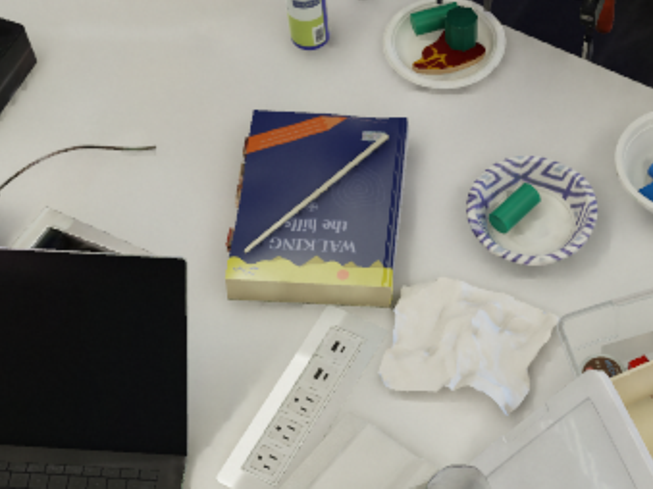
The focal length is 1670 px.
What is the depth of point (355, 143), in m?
1.95
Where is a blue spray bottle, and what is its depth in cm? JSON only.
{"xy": [309, 2], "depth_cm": 202.5}
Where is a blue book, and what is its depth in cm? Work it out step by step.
Location: (357, 247)
Edges: (235, 204), (400, 213)
Apparent size = sqrt((400 - 235)**2 + (213 - 204)**2) = 165 px
True size ~ 18.9 cm
Depth = focal length * true size / apparent size = 1670 * 18.9 / 165 = 191.3 cm
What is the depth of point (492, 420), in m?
1.78
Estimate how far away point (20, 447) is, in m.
1.74
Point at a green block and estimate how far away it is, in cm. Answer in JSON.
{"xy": [457, 18], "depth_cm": 205.9}
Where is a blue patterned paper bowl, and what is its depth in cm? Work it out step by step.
Location: (574, 212)
Edges: (466, 210), (597, 210)
Apparent size = 597 - 466 = 131 px
True size ~ 14.9 cm
Depth = focal length * true size / apparent size = 1670 * 14.9 / 131 = 189.9 cm
